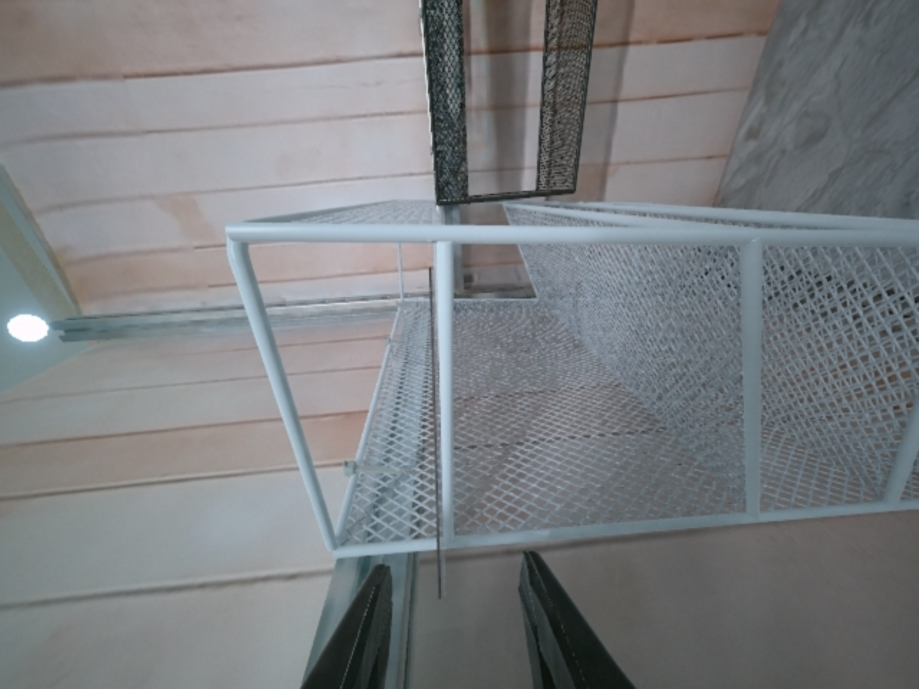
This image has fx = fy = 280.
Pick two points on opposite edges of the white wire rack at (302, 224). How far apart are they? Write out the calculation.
Real size ≈ 16.5 cm
Edges: (569, 201), (598, 535)
Size in the image = sqrt((598 - 569)^2 + (535 - 201)^2) = 335 px
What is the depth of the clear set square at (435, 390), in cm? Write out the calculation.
Real size ≈ 12.5 cm
Edges: (431, 268), (442, 598)
Size in the image = sqrt((442 - 431)^2 + (598 - 268)^2) = 330 px
Distance = focal length * real size / size in the image = 280 * 12.5 / 330 = 10.6 cm
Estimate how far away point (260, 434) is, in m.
0.24
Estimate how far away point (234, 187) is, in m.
0.38
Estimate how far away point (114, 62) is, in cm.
32.0
